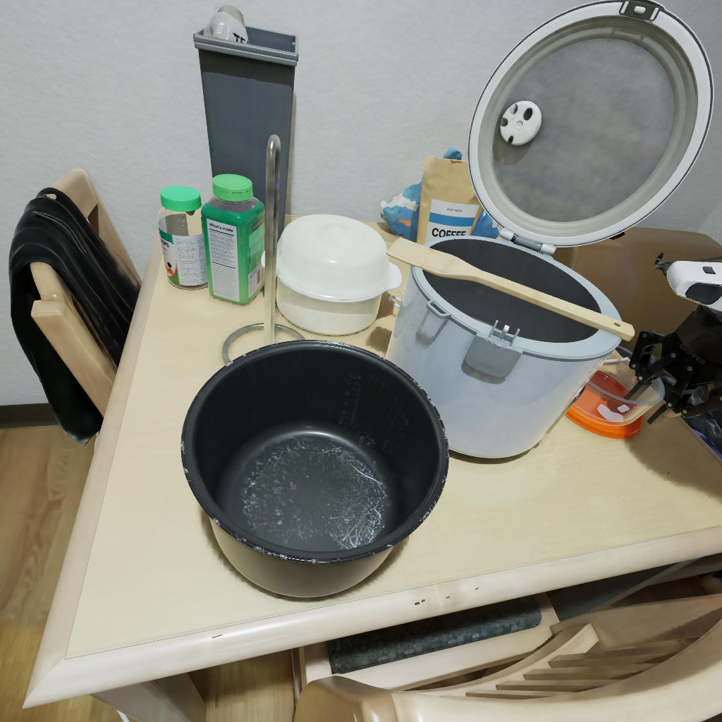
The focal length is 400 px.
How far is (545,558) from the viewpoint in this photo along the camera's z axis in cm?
46.4

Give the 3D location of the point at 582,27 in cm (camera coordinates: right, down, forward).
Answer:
(25.0, -37.6, 45.1)

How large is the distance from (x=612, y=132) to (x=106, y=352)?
2.800 ft

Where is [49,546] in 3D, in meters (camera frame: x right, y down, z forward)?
(-0.833, 0.495, 1.071)

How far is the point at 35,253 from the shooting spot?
1.746 feet

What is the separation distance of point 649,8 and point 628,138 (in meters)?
0.123

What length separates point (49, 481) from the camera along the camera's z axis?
1193 millimetres

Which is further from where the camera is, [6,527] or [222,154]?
[6,527]

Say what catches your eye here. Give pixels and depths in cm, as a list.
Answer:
- rice cooker inner pot (364,450): 51.7 cm
- white round container (350,244): 63.0 cm
- lidded plastic container (318,314): 65.1 cm
- metal paper towel holder (270,266): 50.6 cm
- green lidded bottle (245,222): 60.4 cm
- wooden spatula (577,312): 46.0 cm

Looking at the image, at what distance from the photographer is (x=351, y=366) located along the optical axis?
18.14 inches

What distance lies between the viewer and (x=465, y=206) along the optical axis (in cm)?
86.4

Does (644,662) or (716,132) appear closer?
(644,662)

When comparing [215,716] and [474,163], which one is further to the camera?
[215,716]

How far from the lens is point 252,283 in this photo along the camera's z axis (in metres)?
0.691

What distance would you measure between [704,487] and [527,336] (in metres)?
0.330

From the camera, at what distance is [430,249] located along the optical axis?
0.520 m

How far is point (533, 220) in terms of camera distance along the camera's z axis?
57.5cm

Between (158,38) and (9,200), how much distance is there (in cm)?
47.5
